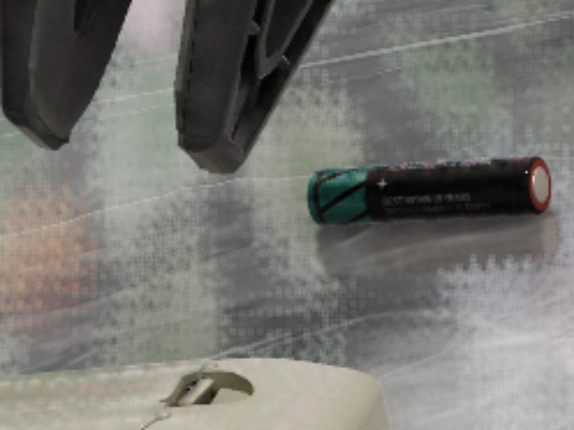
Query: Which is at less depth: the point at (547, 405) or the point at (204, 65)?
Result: The point at (204, 65)
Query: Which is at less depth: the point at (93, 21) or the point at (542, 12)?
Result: The point at (93, 21)
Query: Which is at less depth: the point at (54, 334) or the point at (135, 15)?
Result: The point at (54, 334)
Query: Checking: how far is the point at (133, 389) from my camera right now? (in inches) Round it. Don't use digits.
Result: Sixteen inches
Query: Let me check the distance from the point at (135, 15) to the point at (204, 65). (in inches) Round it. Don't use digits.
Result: Sixteen inches
